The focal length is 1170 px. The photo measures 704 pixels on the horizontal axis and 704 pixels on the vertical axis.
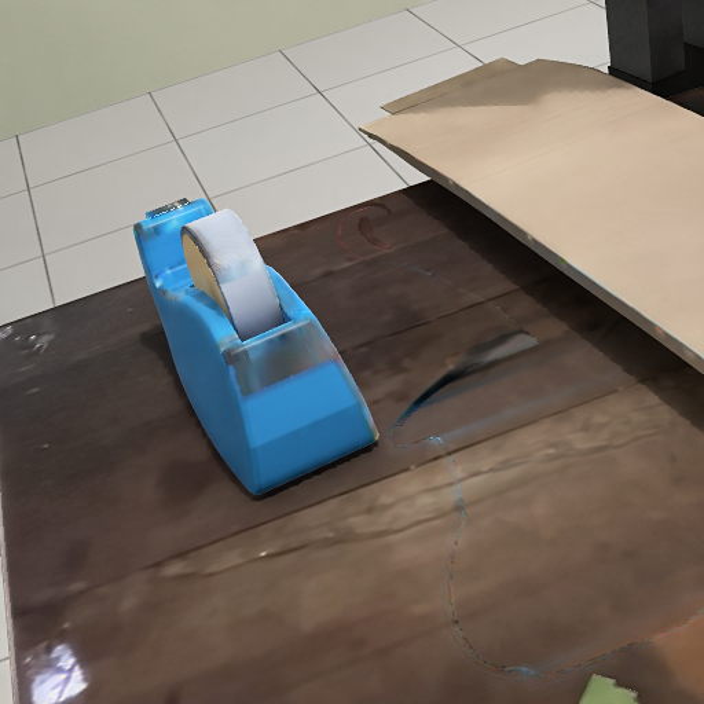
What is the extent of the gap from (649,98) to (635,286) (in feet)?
0.79

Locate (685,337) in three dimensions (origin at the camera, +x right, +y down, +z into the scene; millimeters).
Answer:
(165, -7, 581)

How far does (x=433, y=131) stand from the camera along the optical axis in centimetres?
85.4

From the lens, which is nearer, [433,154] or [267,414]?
[267,414]

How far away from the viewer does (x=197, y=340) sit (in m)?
0.63

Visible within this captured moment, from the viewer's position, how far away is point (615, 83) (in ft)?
2.79

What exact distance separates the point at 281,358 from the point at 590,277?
18.1cm

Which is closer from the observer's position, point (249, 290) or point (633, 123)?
point (249, 290)

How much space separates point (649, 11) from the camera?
1.25 metres

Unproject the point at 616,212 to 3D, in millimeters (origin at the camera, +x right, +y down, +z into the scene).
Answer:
(157, -83, 693)

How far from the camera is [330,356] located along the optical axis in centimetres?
59.1

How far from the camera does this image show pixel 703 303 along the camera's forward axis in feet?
1.97

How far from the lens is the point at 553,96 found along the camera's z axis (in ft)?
2.81

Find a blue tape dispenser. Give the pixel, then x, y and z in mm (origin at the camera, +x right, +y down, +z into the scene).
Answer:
(266,415), at (-43, 32, 587)

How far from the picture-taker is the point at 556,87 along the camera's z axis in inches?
34.23

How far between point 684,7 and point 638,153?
26.79 inches

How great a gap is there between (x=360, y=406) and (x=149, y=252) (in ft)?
0.60

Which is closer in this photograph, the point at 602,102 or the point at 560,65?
the point at 602,102
